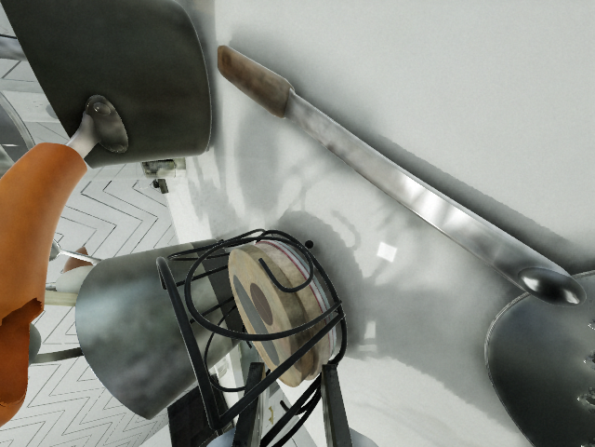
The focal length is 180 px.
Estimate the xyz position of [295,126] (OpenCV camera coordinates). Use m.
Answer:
(-0.001, -0.059, 0.109)

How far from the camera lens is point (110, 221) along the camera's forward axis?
2.491 feet

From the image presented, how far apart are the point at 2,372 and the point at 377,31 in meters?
0.199

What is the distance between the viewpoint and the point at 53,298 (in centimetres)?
18.1

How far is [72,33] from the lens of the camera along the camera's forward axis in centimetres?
11.7

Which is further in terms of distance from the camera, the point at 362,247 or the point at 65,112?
the point at 65,112

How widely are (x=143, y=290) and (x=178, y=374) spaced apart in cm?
10.3

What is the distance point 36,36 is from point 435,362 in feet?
0.927

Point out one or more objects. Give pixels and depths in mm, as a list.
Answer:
- steel skimmer (527, 375): 55 mm
- coaster (281, 258): 113 mm
- small wire stand (203, 377): 61 mm

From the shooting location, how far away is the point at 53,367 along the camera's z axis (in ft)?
2.628

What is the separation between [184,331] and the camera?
0.210ft

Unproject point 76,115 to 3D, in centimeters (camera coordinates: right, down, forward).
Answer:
(-16.4, -8.0, 13.3)

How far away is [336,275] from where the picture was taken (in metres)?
0.115

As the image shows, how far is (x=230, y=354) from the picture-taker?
1.933ft

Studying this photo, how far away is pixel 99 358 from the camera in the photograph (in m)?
0.169

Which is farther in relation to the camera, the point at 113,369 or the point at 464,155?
the point at 113,369

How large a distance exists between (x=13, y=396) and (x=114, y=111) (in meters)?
0.175
